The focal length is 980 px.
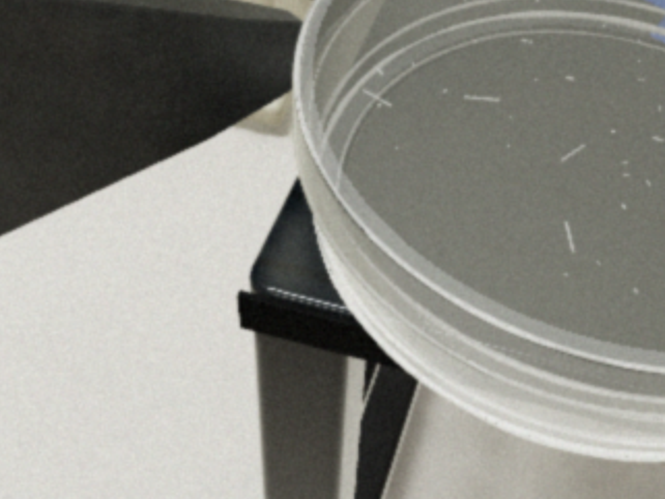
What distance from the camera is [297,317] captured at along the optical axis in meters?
0.132

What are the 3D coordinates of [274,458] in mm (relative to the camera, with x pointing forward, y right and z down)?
(166, -9, 34)

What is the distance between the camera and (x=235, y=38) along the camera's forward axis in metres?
0.130

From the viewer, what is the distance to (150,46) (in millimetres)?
124

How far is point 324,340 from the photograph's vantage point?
134 mm

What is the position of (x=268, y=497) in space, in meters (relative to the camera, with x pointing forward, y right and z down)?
(0.178, -0.011, 0.044)

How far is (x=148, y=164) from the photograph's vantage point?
0.445 ft

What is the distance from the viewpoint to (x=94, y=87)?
0.123 m

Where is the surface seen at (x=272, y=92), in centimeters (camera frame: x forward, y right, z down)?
(14.2, -0.8, -2.2)

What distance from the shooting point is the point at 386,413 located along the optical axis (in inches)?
10.79

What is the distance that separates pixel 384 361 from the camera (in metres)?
0.134

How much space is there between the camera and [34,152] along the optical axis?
124mm
